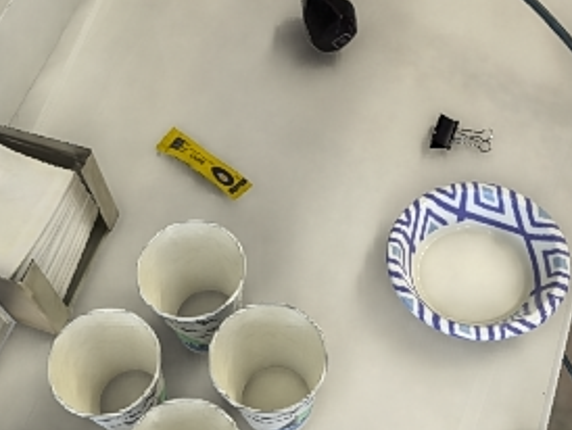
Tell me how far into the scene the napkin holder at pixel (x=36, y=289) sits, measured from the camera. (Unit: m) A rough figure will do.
0.67 meters
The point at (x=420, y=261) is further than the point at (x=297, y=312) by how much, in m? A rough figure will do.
0.14 meters
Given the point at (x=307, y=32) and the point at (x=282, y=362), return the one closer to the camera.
The point at (x=282, y=362)
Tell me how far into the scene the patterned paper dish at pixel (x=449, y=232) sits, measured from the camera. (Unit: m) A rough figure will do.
0.77 meters
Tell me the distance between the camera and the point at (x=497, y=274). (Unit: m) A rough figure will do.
0.74 meters
